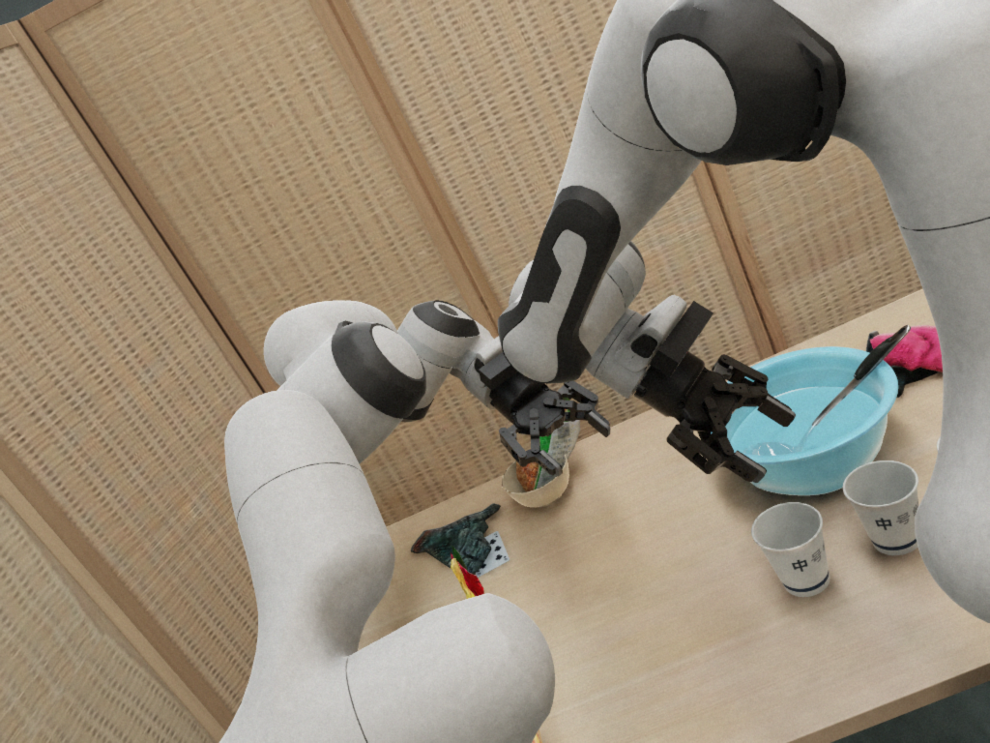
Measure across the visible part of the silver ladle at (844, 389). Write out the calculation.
Actual size ≈ 17.9 cm
Edge pixels: (812, 425), (905, 325)
Size in pixels = √((905 - 812)² + (425 - 325)²) = 137 px
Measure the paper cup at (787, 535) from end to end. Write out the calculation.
Actual size ≈ 10.7 cm
Edge pixels: (783, 503), (795, 595)
Size in pixels = √((795 - 783)² + (595 - 503)²) = 93 px
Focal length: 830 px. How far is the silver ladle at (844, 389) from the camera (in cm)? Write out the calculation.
Depth = focal length × actual size / size in pixels = 830 × 17.9 / 137 = 108.4 cm
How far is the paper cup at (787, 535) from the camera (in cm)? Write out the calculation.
Depth = focal length × actual size / size in pixels = 830 × 10.7 / 93 = 95.5 cm
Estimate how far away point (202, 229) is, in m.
1.596
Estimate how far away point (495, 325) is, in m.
1.718
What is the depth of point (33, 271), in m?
1.386
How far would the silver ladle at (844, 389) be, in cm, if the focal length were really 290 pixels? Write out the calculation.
Depth = focal length × actual size / size in pixels = 290 × 17.9 / 137 = 37.9 cm
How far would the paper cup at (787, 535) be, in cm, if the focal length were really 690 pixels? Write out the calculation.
Depth = focal length × actual size / size in pixels = 690 × 10.7 / 93 = 79.4 cm
